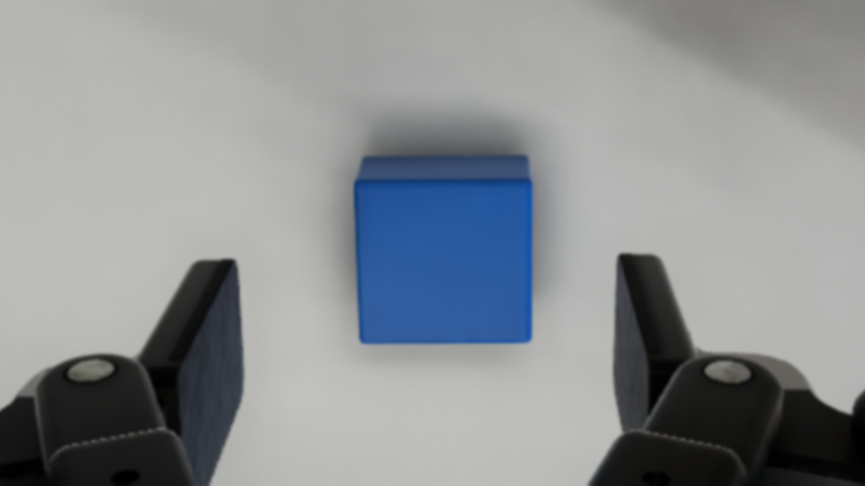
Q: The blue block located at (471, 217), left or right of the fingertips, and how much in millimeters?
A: right 6
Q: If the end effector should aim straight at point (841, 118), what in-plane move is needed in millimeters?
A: right 69; up 19
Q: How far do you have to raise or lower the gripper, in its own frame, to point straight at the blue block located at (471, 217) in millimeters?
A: up 6
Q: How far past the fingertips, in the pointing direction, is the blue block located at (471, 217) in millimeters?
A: 22
